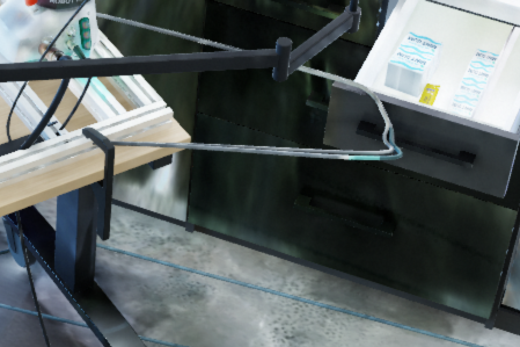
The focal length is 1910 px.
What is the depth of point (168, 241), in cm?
436.0
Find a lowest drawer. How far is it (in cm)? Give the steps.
Position in the image: (459, 259)
Edges: (192, 170), (503, 264)
Span in pixels = √((503 − 192)² + (264 − 170)²) = 325 px
Physical span ≈ 71.1 cm
Depth = focal length × physical span / span in pixels = 1910 × 71.1 / 325 = 417.8 cm
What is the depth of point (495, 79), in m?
3.629
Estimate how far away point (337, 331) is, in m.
4.201
